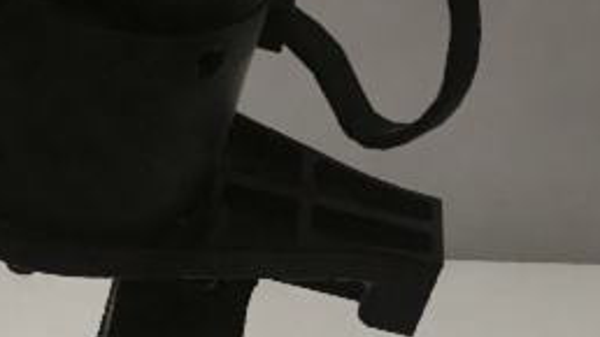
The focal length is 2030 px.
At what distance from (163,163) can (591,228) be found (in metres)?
0.556

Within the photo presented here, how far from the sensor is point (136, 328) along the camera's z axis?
0.365 metres

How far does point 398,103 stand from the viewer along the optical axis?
0.840 meters

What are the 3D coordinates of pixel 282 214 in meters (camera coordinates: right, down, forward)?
(-0.003, 0.009, 0.373)

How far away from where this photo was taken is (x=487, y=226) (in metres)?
0.870

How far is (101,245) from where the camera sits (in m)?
0.347

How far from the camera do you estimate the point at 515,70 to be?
0.841 meters

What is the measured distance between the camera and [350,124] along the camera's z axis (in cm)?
34.6

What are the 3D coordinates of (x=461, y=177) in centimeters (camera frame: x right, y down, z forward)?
(6.8, 0.4, 85.9)

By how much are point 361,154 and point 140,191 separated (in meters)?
0.506

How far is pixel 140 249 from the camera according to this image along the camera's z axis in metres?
0.350

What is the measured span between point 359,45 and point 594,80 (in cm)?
10.1

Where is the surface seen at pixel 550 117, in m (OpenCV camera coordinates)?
(0.104, -0.021, 0.853)

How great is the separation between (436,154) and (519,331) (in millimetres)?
84

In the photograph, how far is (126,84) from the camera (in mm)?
327

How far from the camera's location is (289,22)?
34.5 cm
